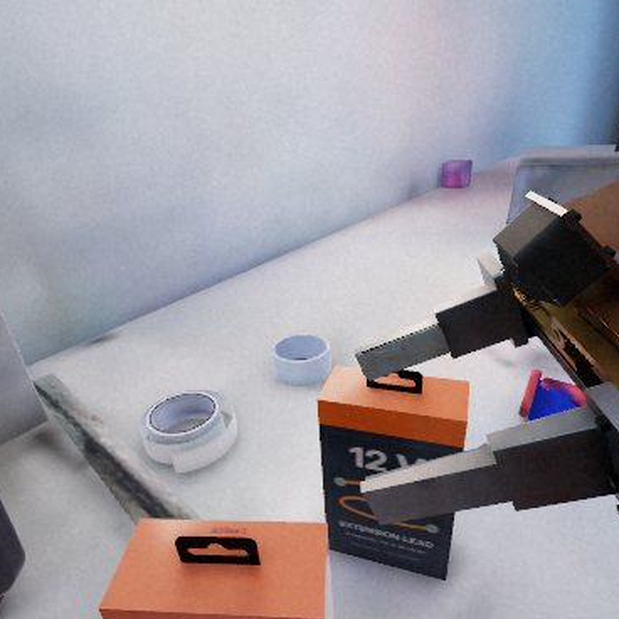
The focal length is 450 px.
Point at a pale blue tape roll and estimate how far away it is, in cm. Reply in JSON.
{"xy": [320, 365], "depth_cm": 67.6}
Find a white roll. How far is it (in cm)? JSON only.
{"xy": [160, 414], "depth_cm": 60.3}
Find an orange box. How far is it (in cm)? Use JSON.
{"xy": [221, 608], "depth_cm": 20.9}
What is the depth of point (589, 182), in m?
1.07
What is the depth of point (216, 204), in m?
1.05
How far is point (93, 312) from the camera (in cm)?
89.1
